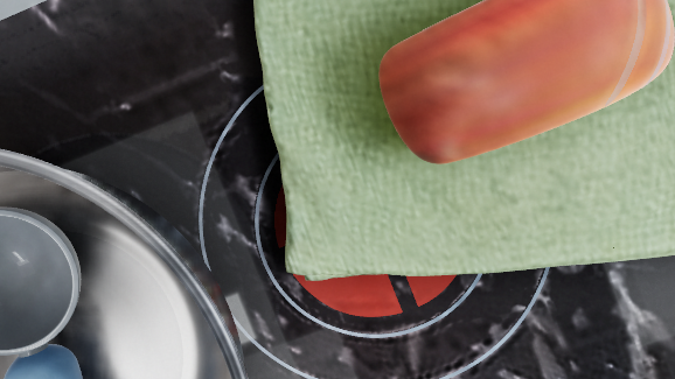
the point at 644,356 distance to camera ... 16.0 cm
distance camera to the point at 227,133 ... 14.5 cm
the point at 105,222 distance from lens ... 14.5 cm
